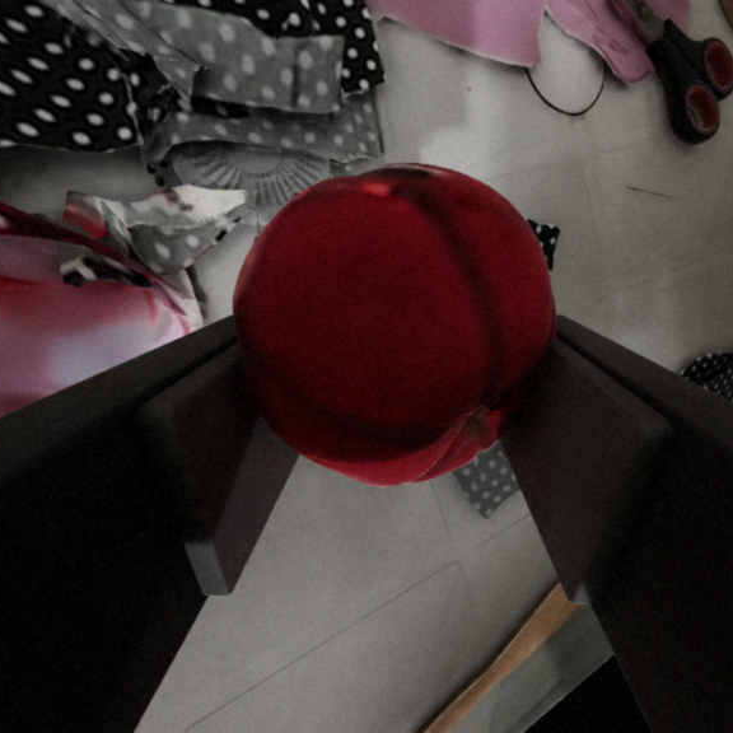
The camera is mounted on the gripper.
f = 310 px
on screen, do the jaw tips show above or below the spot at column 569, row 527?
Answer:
above
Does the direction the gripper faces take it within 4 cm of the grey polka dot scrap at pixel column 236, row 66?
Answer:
no
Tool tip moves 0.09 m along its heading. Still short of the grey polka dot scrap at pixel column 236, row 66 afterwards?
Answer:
no
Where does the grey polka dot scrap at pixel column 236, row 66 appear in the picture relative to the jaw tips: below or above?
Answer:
above
